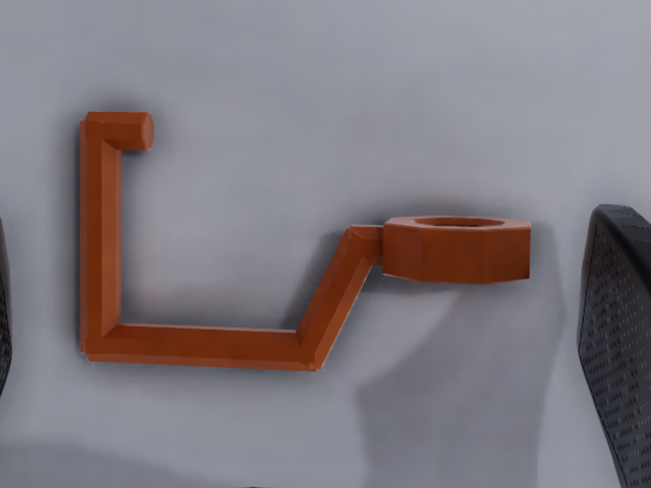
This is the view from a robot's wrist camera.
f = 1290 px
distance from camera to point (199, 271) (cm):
21
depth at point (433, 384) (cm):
21
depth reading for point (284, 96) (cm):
21
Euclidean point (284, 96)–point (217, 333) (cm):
4
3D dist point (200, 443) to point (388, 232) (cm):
5
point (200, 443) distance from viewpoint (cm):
21
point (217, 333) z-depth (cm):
20
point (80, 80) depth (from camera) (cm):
21
